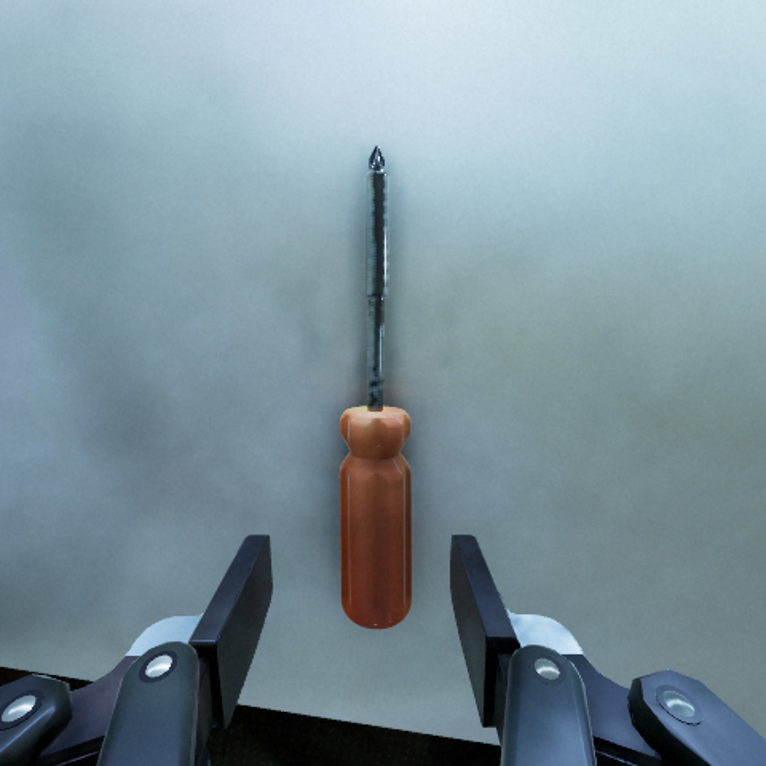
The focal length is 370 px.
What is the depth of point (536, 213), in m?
0.162
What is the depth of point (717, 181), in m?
0.164
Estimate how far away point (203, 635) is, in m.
0.073
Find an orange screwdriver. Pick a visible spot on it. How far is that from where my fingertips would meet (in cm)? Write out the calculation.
Where the fingertips would meet: pixel (361, 557), depth ≈ 11.4 cm
Orange screwdriver: pixel (372, 535), depth ≈ 14.3 cm
Ahead = object depth - fingertip depth = 14.3 - 11.4 = 2.9 cm
Right of the fingertips ≈ 0.3 cm
Down from the fingertips ≈ 0.5 cm
Straight-line distance = sqrt(ahead^2 + right^2 + down^2) = sqrt(2.9^2 + 0.3^2 + 0.5^2) = 3.0 cm
